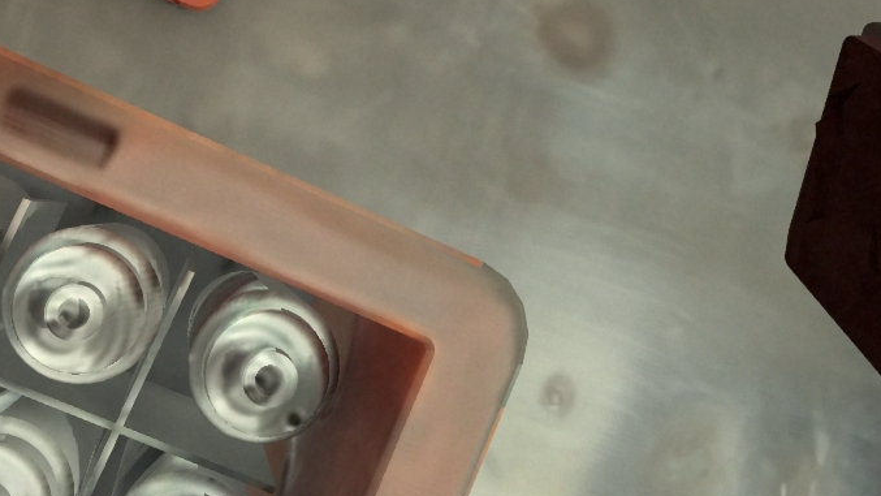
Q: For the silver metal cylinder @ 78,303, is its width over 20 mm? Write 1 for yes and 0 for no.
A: 1
